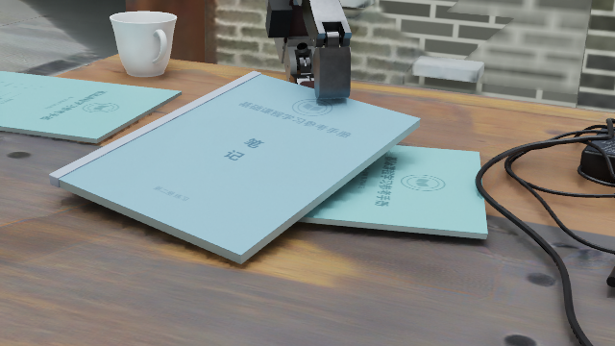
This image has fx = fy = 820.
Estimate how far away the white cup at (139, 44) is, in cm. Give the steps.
Physical size ~ 7.3 cm
Endpoints: (117, 44), (172, 44)
Size in the image = 172 - 117 = 55 px
Distance = focal length * physical size / size in the image = 820 * 7.3 / 55 = 108.8 cm
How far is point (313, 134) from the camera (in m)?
0.794
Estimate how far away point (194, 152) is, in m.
0.758
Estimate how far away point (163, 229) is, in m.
0.656
